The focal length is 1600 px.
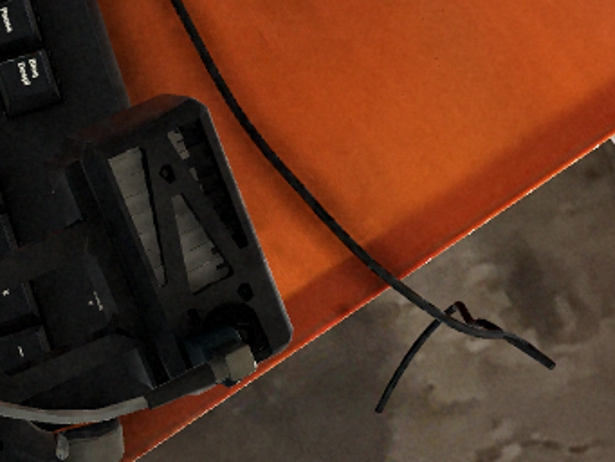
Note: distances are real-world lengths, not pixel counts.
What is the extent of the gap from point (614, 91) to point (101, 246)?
254 millimetres

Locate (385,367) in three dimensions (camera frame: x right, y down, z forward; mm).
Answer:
(63, 110, 1294)

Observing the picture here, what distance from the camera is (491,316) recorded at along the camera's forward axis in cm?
130.2

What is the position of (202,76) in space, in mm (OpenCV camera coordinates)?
(-37, -55, 565)

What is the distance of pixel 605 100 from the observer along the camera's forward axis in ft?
1.870

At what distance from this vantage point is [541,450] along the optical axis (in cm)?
129.3

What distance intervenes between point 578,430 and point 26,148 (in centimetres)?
85.3

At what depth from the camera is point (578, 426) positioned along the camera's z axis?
1296mm

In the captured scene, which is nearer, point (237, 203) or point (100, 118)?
point (237, 203)

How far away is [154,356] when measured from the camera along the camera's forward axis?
0.388m

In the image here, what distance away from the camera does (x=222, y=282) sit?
0.385 meters

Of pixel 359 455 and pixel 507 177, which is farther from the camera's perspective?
pixel 359 455

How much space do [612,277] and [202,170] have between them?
96.8 centimetres

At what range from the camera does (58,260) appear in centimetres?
37.3

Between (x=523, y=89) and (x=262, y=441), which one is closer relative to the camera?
(x=523, y=89)

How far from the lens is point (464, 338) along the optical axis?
1.300m

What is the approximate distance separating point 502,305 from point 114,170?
95.7cm
